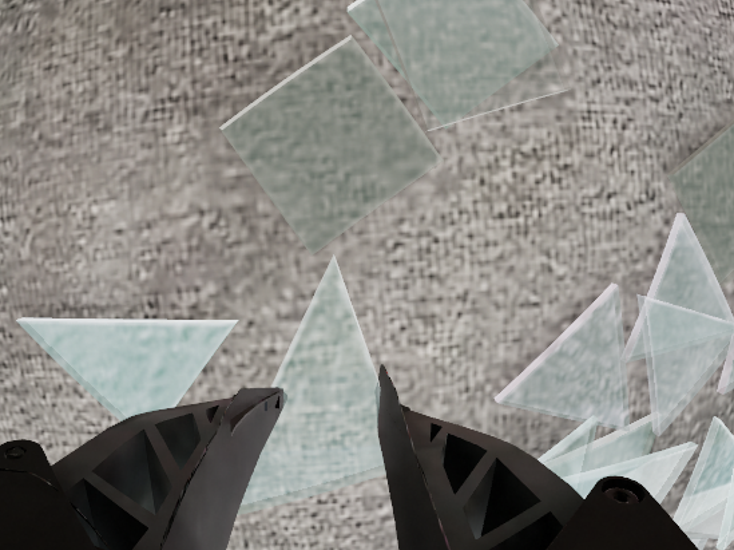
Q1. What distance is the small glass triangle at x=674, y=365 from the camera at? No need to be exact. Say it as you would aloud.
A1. Sixteen centimetres

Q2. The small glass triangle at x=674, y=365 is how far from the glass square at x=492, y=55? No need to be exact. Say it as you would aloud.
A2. Thirteen centimetres

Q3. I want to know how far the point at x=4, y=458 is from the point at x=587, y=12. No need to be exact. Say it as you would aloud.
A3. Twenty centimetres

